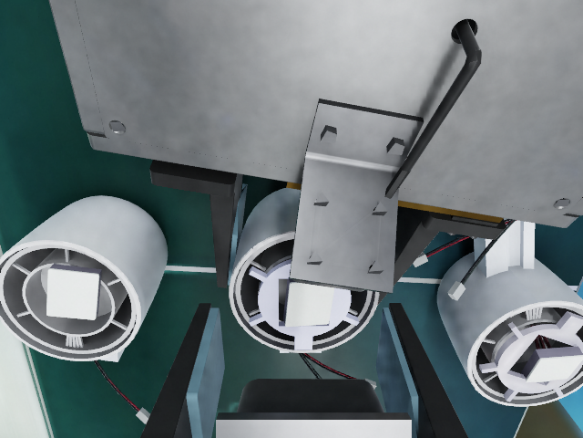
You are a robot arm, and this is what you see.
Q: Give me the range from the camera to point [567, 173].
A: 4.6 inches.
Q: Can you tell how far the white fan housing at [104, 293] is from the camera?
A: 7.4 inches.
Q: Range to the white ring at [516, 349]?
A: 7.0 inches.
